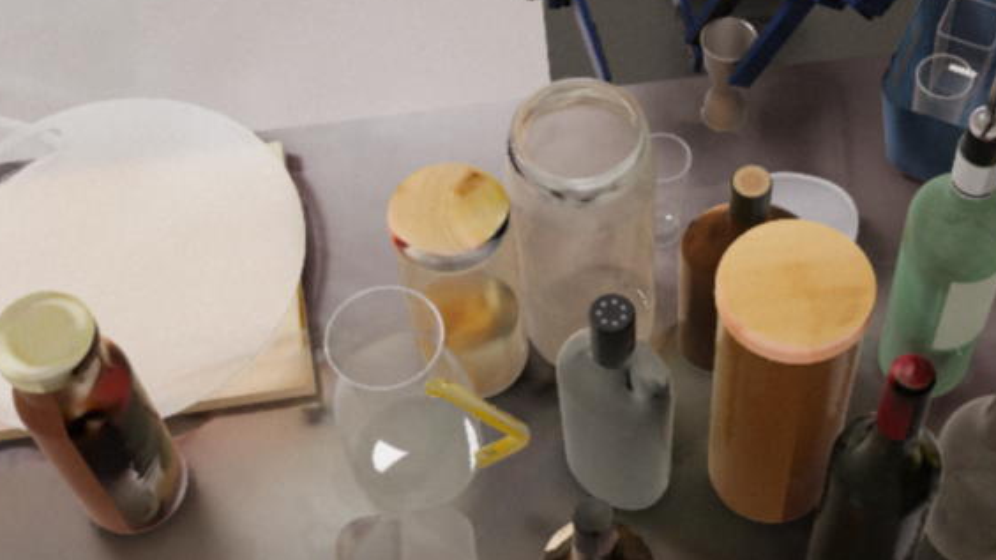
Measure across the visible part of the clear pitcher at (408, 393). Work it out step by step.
Actual size ≈ 10.4 cm
Edges: (342, 443), (456, 357)
Size in pixels = √((456 - 342)² + (443 - 357)²) = 143 px
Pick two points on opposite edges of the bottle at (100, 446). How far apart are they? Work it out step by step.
Actual size ≈ 8.1 cm
Edges: (58, 471), (158, 413)
Size in pixels = √((158 - 58)² + (471 - 413)²) = 116 px
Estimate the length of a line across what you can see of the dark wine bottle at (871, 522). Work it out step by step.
Actual size ≈ 7.1 cm
Edges: (817, 507), (923, 538)
Size in pixels = √((923 - 817)² + (538 - 507)²) = 110 px
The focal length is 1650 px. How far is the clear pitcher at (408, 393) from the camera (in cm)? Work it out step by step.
Distance = focal length · actual size / size in pixels = 1650 · 10.4 / 143 = 120.0 cm
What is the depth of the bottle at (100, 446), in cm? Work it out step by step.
Distance = focal length · actual size / size in pixels = 1650 · 8.1 / 116 = 115.2 cm
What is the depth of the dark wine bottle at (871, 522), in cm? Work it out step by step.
Distance = focal length · actual size / size in pixels = 1650 · 7.1 / 110 = 106.5 cm
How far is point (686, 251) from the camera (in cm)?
119.3
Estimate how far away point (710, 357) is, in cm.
129.0
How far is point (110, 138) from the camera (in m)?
1.45
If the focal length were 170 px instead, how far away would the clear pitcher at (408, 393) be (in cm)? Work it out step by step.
Distance = focal length · actual size / size in pixels = 170 · 10.4 / 143 = 12.4 cm
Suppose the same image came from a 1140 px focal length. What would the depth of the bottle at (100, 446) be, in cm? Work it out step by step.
Distance = focal length · actual size / size in pixels = 1140 · 8.1 / 116 = 79.6 cm
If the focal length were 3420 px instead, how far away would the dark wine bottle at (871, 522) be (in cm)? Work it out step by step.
Distance = focal length · actual size / size in pixels = 3420 · 7.1 / 110 = 220.7 cm
